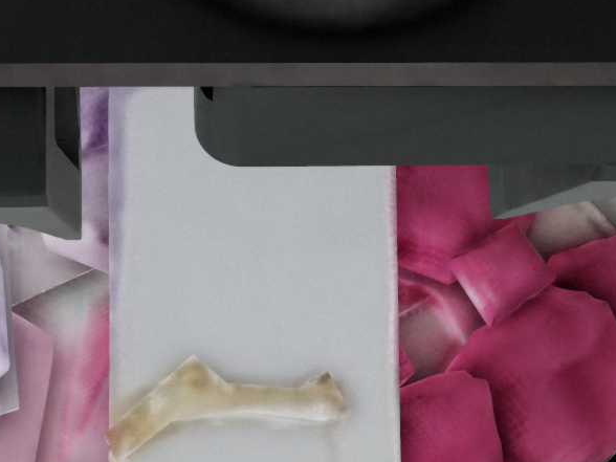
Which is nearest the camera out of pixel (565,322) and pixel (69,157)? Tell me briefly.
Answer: It's pixel (69,157).
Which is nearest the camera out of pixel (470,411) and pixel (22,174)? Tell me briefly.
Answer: It's pixel (22,174).
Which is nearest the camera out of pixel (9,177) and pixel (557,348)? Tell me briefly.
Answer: It's pixel (9,177).
